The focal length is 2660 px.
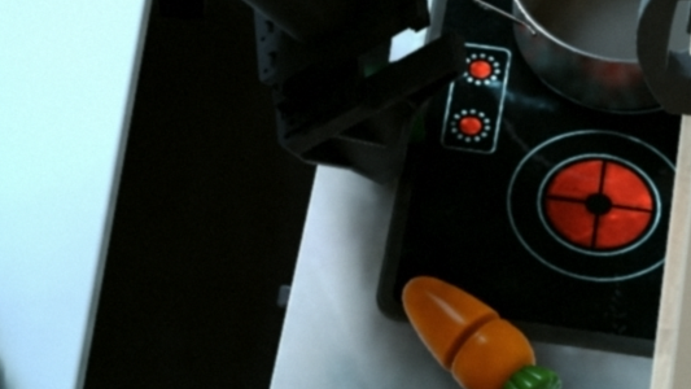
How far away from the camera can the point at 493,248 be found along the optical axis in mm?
1319

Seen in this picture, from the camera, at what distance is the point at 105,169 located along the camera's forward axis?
1.491 metres

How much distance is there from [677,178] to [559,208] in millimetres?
313

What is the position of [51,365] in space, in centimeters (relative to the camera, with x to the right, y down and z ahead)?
(-15.7, 9.1, 141.7)

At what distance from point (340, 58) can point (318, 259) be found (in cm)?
12.0

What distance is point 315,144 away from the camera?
1.266m

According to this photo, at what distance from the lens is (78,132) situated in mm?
1505

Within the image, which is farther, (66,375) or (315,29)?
(66,375)

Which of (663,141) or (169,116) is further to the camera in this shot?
(169,116)

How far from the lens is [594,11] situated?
1.406m

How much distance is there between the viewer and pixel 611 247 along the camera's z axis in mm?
1320

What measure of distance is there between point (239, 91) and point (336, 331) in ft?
2.639

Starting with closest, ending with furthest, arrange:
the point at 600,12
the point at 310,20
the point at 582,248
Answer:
the point at 310,20, the point at 582,248, the point at 600,12

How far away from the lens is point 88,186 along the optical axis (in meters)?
1.484

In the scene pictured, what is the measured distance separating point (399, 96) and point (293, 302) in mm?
128

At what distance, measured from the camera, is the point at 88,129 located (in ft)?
4.943

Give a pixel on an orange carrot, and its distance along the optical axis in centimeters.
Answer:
(516, 377), 124.4 centimeters

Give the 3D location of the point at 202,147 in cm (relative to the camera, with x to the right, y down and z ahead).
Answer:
(-11.0, -3.7, 205.2)
